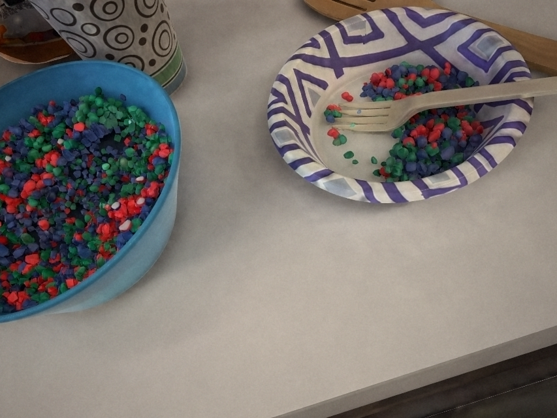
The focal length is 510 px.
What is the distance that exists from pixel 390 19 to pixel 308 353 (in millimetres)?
219

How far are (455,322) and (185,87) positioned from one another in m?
0.259

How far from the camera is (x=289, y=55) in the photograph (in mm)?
388

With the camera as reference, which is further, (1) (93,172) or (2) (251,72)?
(2) (251,72)

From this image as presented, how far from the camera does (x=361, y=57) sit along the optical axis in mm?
351

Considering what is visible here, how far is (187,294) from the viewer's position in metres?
0.303

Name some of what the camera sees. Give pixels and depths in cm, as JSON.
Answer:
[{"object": "disposable fork", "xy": [509, 90], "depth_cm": 27.9}]

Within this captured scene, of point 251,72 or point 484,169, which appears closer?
point 484,169

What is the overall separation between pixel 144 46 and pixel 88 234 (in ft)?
0.432

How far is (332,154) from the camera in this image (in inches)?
13.00

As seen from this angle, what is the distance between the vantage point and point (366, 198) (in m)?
0.270

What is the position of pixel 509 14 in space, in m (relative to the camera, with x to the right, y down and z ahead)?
(0.162, -0.137, 0.361)

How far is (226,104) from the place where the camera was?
1.233ft

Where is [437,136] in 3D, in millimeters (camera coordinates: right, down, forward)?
(96, -44, 309)

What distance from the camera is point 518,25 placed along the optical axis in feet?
1.162

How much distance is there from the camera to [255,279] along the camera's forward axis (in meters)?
0.298

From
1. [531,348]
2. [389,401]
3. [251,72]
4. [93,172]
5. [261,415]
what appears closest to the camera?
[261,415]

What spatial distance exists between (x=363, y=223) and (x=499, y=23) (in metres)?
0.182
